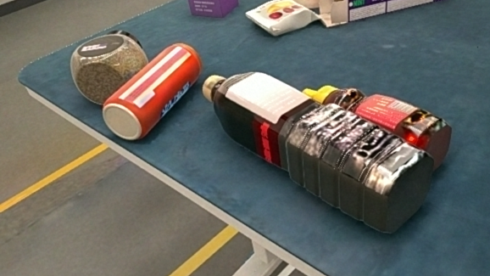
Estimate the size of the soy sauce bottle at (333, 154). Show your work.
True size ≈ 23.2 cm
Edge pixels: (213, 89), (423, 202)
Size in the image = sqrt((423 - 213)^2 + (202 - 89)^2) = 238 px
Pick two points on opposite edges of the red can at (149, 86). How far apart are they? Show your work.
True size ≈ 5.5 cm
Edge pixels: (136, 73), (170, 107)
Size in the image = sqrt((170 - 136)^2 + (107 - 73)^2) = 48 px
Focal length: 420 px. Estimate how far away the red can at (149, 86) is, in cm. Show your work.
Distance from the camera = focal length * true size / size in the image = 420 * 5.5 / 48 = 48.1 cm
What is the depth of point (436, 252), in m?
0.325
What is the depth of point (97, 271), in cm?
123.4
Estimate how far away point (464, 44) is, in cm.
57.9
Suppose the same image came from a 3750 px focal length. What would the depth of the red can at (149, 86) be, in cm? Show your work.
Distance from the camera = focal length * true size / size in the image = 3750 * 5.5 / 48 = 429.7 cm
